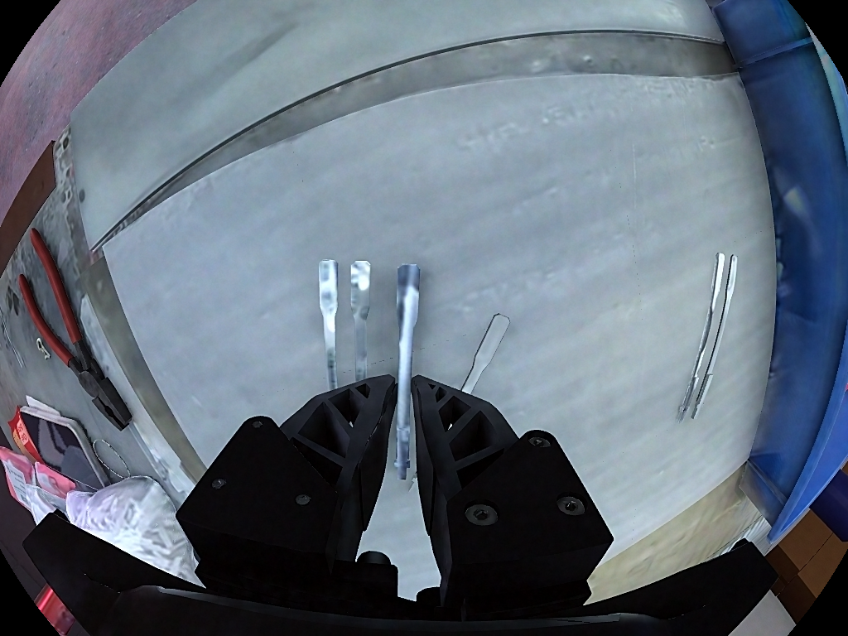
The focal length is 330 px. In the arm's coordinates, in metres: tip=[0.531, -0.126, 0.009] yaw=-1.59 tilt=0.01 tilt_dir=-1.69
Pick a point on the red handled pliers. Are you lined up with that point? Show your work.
Red handled pliers: pixel (108, 404)
Where the gripper would land: (405, 368)
Error right in the picture: about -0.193 m
Error up in the picture: about -0.040 m
Picture right, in the arm's axes = (cos(yaw), sin(yaw)) = (cos(-1.59), sin(-1.59)) = (-0.019, -1.000)
Picture up, in the arm's axes = (-sin(yaw), cos(yaw)) = (1.000, -0.019)
Move = error right * picture right + error up * picture up = -0.193 * (-0.019, -1.000) + (-0.040) * (1.000, -0.019) = (-0.036, 0.194) m
New position = tip + move = (0.531, -0.126) + (-0.036, 0.194) = (0.495, 0.068) m
Distance to move = sqrt((-0.036)^2 + 0.194^2) = 0.197 m
Lined up (within 0.02 m)? 0.197 >= 0.02, so no
